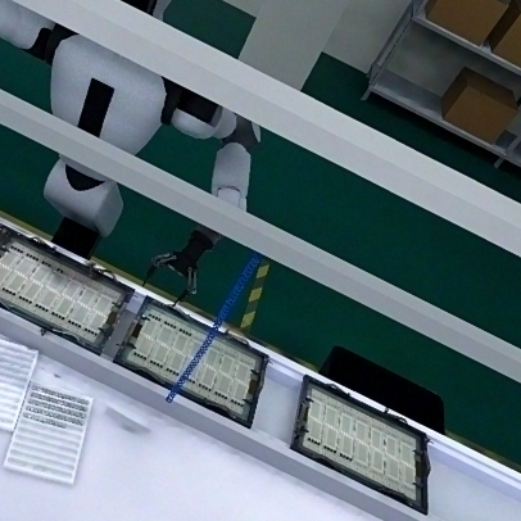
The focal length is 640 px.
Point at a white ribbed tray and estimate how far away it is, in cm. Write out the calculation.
Position in the image: (32, 443)
Opposite edges: (16, 423), (83, 442)
Size in pixels = sqrt((83 - 16)**2 + (442 - 423)**2) = 70 px
Actual size ~ 14.8 cm
Depth = focal length * actual size / size in pixels = 640 * 14.8 / 70 = 135.3 cm
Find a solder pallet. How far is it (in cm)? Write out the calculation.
Position in the image: (329, 390)
Opposite edges: (297, 408), (429, 473)
Size in pixels = sqrt((429 - 297)**2 + (473 - 408)**2) = 147 px
Actual size ~ 37.9 cm
Depth = focal length * actual size / size in pixels = 640 * 37.9 / 147 = 165.0 cm
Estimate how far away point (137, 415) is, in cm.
150.8
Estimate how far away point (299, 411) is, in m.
1.61
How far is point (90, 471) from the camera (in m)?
1.37
